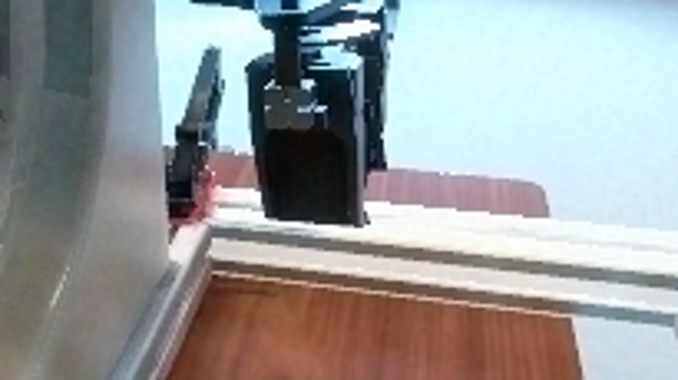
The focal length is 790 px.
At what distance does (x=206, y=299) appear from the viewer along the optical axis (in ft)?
1.506

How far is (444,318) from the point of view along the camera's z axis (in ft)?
1.500

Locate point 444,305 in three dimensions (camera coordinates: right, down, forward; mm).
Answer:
(56, 62, 467)

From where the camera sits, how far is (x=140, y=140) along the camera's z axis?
1.145 ft

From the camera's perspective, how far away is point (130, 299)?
0.361m

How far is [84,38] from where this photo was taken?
297 mm

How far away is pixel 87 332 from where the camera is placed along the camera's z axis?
1.030 ft

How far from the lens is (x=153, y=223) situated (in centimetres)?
38.2

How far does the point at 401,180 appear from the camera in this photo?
586 mm

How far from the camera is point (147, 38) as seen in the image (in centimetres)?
34.2
